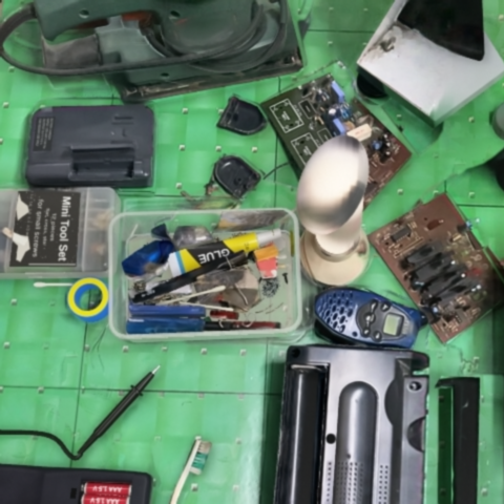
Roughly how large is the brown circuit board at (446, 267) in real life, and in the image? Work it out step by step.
Actual size ~ 13.0 cm
Edge pixels: (406, 212), (481, 316)
Size in the image = sqrt((481 - 406)**2 + (316 - 212)**2) = 128 px
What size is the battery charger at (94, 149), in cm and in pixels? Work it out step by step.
Actual size ~ 12.6 cm
Edge pixels: (28, 149), (157, 149)
Size in the image = 157 - 28 = 129 px
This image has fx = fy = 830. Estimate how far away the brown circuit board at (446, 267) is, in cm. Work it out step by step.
Distance from the camera = focal length * actual size / size in the image = 830 * 13.0 / 128 = 84.3 cm
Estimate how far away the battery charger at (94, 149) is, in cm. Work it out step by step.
Distance from the camera = focal length * actual size / size in the image = 830 * 12.6 / 129 = 81.1 cm
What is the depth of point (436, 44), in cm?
84.3
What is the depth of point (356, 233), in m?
0.71
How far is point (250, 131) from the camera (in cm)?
86.4
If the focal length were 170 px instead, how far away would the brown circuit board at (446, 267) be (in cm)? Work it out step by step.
Distance from the camera = focal length * actual size / size in the image = 170 * 13.0 / 128 = 17.3 cm
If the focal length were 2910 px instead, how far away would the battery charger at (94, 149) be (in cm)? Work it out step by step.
Distance from the camera = focal length * actual size / size in the image = 2910 * 12.6 / 129 = 284.2 cm
